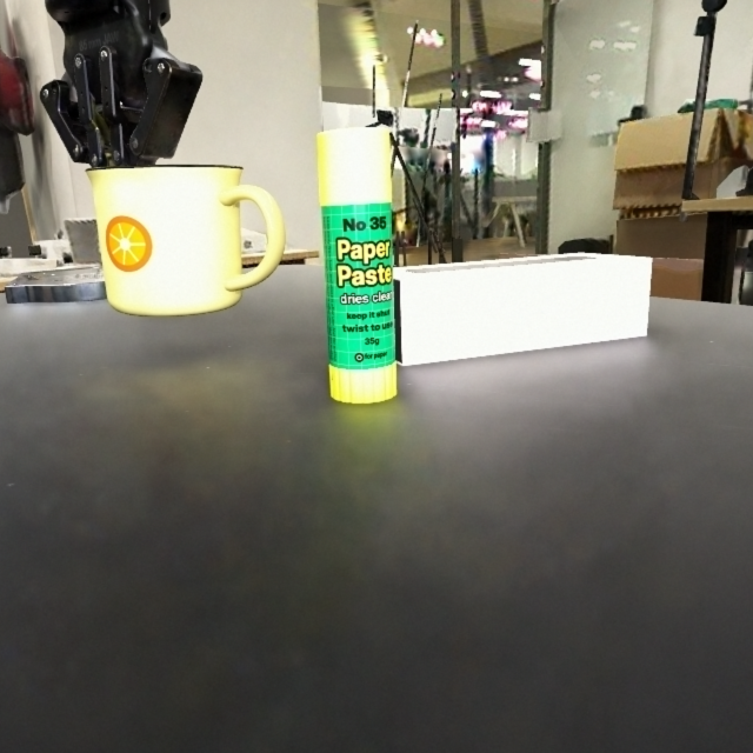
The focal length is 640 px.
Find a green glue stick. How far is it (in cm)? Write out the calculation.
Position in the image: (362, 334)
Edge pixels: (356, 204), (362, 403)
Size in the image = √((362 − 356)² + (403 − 204)²) = 199 px
Real size ≈ 8.3 cm
Distance = focal length × real size ÷ size in the image = 640 × 8.3 ÷ 199 = 26.7 cm
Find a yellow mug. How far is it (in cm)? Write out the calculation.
Position in the image: (173, 218)
Edge pixels: (99, 243), (285, 234)
Size in the image = √((285 − 99)² + (243 − 234)²) = 186 px
Real size ≈ 11.3 cm
Distance = focal length × real size ÷ size in the image = 640 × 11.3 ÷ 186 = 38.9 cm
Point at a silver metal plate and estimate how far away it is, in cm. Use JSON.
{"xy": [30, 291], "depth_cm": 71.5}
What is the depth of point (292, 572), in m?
0.153
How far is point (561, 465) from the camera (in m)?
0.204
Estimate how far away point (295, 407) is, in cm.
28.0
